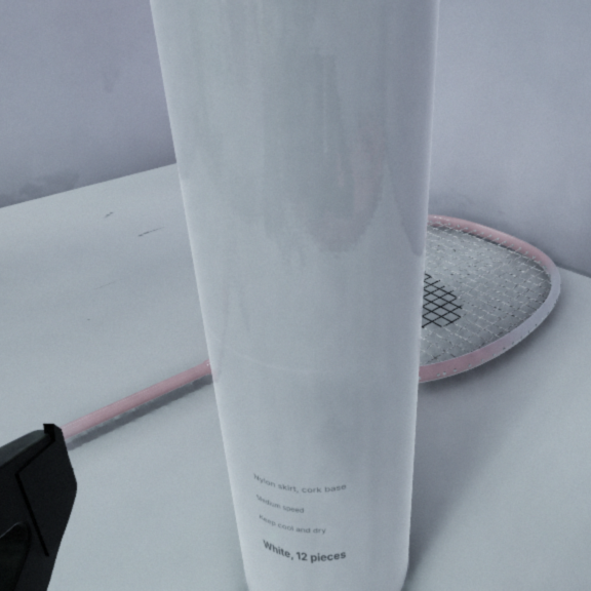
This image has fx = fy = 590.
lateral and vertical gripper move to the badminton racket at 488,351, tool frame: Right 76 millimeters, down 119 millimeters.
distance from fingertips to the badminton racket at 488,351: 252 millimeters.
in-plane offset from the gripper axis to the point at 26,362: Left 196 millimeters, down 132 millimeters.
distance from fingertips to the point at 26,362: 320 millimeters.
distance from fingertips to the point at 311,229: 53 millimeters.
